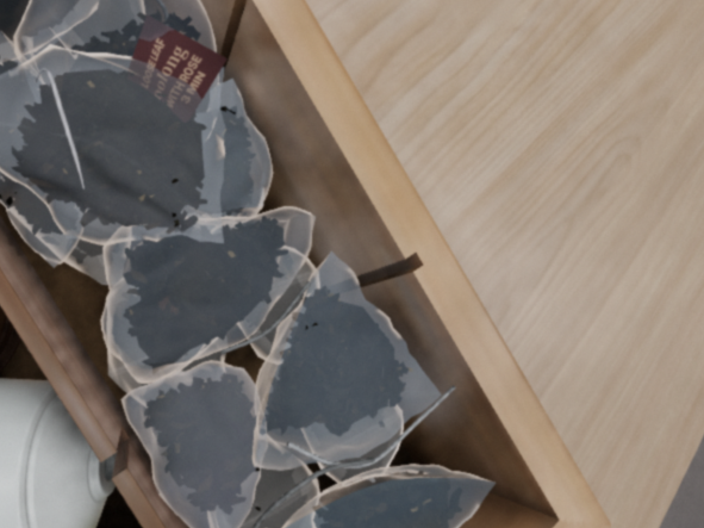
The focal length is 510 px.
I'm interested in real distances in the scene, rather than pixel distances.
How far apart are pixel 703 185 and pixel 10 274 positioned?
0.312 metres

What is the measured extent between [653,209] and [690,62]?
0.099 metres

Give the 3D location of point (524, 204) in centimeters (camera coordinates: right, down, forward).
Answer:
(7.6, -2.6, 22.5)

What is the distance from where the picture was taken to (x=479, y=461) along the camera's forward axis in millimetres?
135

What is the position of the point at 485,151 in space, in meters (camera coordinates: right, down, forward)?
(0.058, -0.048, 0.222)

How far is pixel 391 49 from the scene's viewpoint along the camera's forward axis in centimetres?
21.1

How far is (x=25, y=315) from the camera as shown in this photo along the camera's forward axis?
0.275 feet

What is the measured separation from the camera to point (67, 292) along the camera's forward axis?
0.472 ft

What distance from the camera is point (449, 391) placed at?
119mm

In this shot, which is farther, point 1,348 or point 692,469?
point 692,469

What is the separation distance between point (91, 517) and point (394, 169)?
0.097m

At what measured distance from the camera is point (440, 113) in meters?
0.216

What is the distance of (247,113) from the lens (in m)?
0.141

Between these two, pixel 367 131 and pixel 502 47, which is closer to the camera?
pixel 367 131

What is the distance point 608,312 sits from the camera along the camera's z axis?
9.21 inches

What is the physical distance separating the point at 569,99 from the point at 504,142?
4.9 cm
